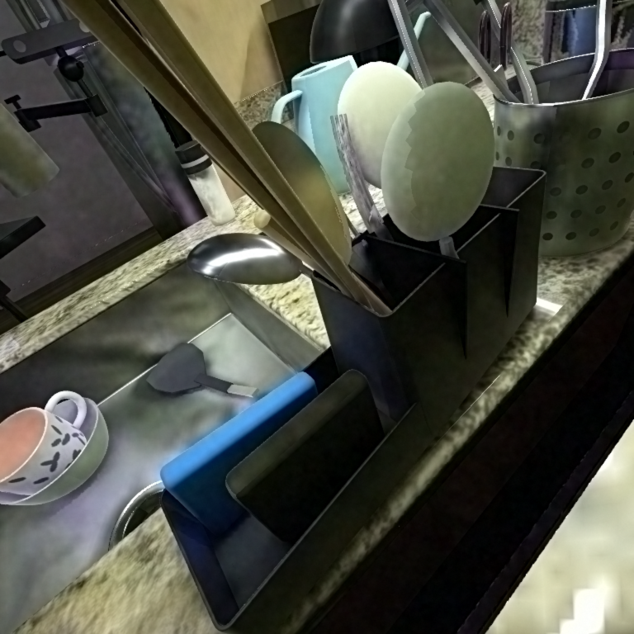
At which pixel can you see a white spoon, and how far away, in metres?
(446, 143), 0.149 metres

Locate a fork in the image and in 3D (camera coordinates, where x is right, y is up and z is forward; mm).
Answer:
(355, 186), at (24, 81, 215)

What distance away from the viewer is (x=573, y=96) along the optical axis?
1.081 feet

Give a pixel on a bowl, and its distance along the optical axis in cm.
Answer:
[67,478], 44.0 cm

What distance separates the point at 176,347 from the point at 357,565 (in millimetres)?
516

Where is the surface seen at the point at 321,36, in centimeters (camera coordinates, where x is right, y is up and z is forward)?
(0.3, 21.2, 26.3)

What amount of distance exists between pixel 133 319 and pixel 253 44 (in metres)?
0.837

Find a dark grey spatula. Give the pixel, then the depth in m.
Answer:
(172, 377), 0.574 m

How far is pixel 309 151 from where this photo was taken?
0.634 feet

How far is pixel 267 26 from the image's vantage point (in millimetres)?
905

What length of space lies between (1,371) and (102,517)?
25.3 centimetres

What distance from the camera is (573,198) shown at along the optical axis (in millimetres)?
285

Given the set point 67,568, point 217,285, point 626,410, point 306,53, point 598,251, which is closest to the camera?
point 598,251

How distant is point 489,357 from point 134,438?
0.502 meters

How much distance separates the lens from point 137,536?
246mm

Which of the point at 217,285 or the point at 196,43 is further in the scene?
the point at 196,43

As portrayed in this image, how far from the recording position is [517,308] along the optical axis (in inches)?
10.33

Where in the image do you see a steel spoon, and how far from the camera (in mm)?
(246,263), 195 mm

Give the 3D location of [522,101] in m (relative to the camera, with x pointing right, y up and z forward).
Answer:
(0.198, 0.208, 0.335)

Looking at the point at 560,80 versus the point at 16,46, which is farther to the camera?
the point at 16,46

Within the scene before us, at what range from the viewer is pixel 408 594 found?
1.182ft

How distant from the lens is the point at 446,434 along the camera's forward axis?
23.6 centimetres
